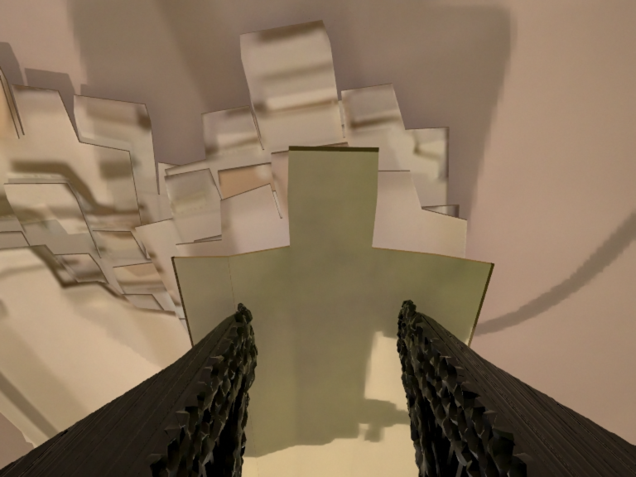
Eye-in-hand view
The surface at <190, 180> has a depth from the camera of 12.0 centimeters.
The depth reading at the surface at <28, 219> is 13.9 centimeters.
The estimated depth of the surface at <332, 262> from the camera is 11.7 centimeters.
